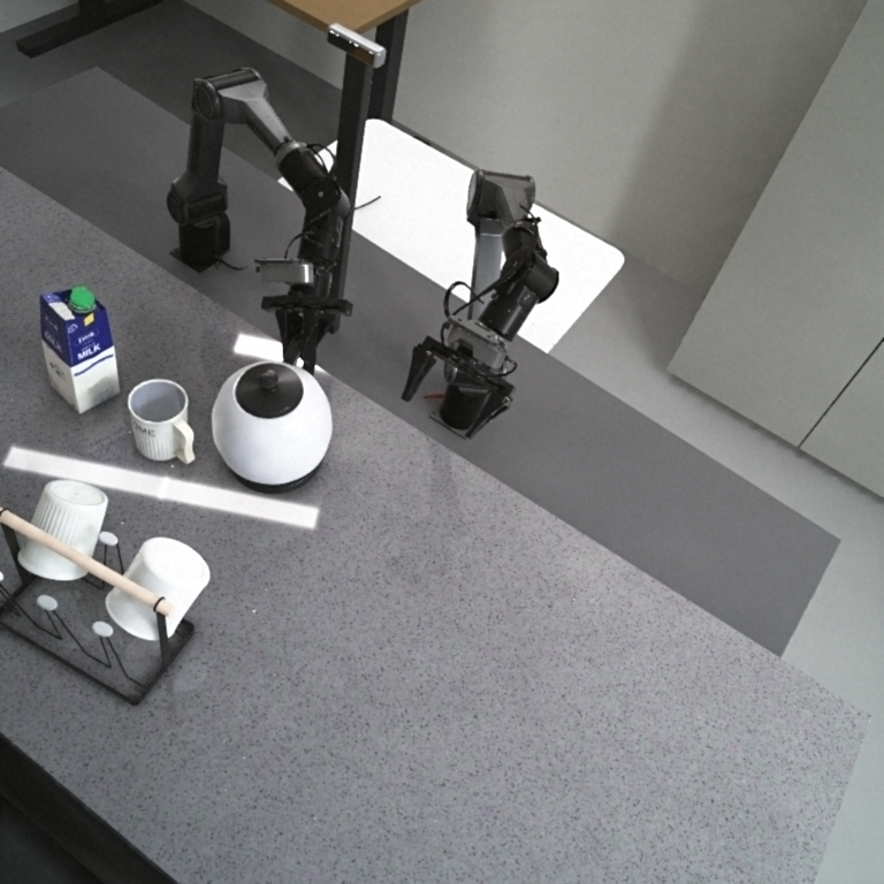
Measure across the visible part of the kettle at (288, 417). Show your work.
Actual size ≈ 16.8 cm
Endpoints: (223, 457), (325, 395)
Apparent size = √((325 − 223)² + (457 − 395)²) = 119 px
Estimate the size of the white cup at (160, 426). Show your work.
Actual size ≈ 12.0 cm
Endpoints: (154, 380), (166, 460)
Apparent size = √((166 − 154)² + (460 − 380)²) = 81 px
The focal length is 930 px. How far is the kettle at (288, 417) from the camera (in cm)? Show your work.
Distance = focal length × actual size ÷ apparent size = 930 × 16.8 ÷ 119 = 131.3 cm
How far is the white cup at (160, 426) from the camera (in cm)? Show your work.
Distance = focal length × actual size ÷ apparent size = 930 × 12.0 ÷ 81 = 137.8 cm
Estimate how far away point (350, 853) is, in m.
1.09
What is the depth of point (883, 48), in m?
1.98
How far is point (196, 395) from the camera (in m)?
1.47
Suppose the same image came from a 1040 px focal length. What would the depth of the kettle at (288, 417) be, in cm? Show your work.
Distance = focal length × actual size ÷ apparent size = 1040 × 16.8 ÷ 119 = 146.8 cm
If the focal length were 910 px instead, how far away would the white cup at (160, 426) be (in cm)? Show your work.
Distance = focal length × actual size ÷ apparent size = 910 × 12.0 ÷ 81 = 134.8 cm
